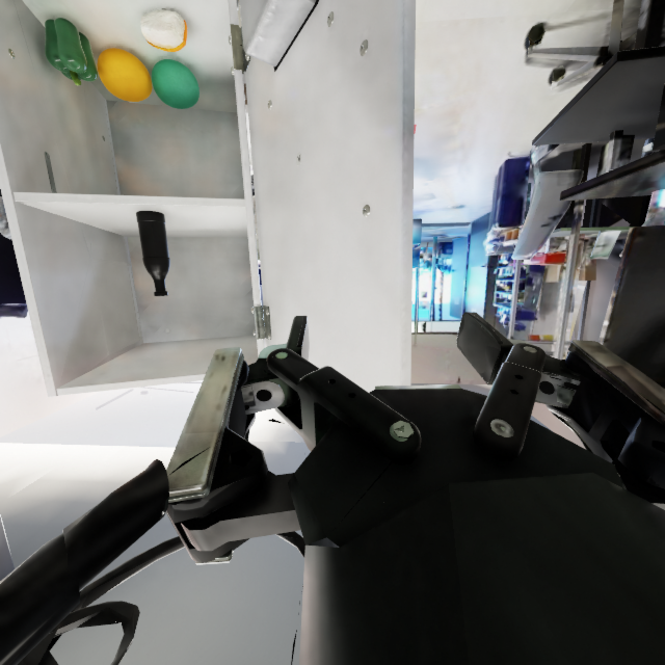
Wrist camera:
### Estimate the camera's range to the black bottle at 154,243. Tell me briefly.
Maybe 370mm.

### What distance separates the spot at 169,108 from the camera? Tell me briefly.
Around 556mm.

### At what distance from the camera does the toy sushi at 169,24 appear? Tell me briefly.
Approximately 356mm.

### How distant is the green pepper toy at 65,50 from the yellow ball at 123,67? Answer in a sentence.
It comes to 61mm.

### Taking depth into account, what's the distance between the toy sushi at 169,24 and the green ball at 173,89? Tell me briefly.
~91mm

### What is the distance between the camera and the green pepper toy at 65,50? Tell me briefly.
Depth: 364mm.

